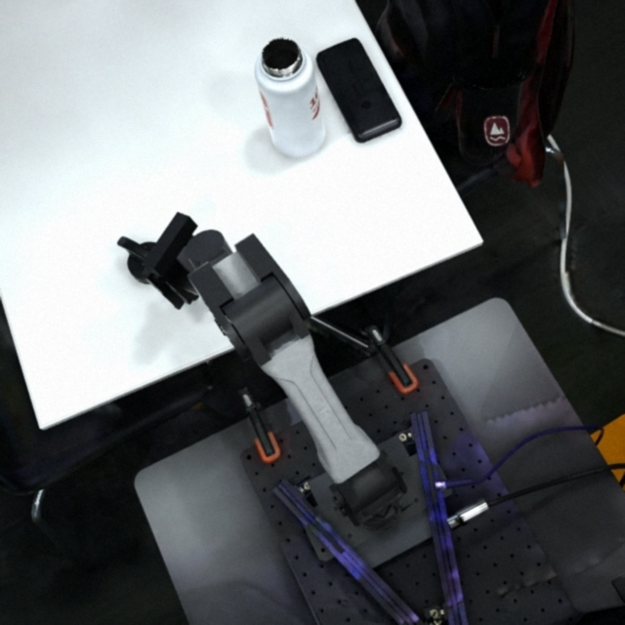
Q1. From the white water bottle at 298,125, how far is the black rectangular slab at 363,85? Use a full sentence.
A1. The actual distance between the white water bottle at 298,125 and the black rectangular slab at 363,85 is close to 0.18m.

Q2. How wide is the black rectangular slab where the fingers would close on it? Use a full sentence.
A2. Side to side, the width of the black rectangular slab is about 0.09m.

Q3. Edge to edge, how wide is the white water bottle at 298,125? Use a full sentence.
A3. The breadth of the white water bottle at 298,125 is about 0.09m.

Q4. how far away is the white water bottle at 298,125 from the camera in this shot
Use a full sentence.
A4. From the lens, the white water bottle at 298,125 is about 1.44m away.

